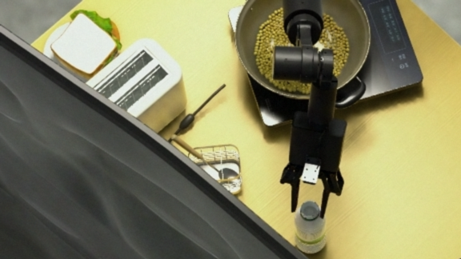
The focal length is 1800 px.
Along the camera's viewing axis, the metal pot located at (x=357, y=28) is 12 feet out.
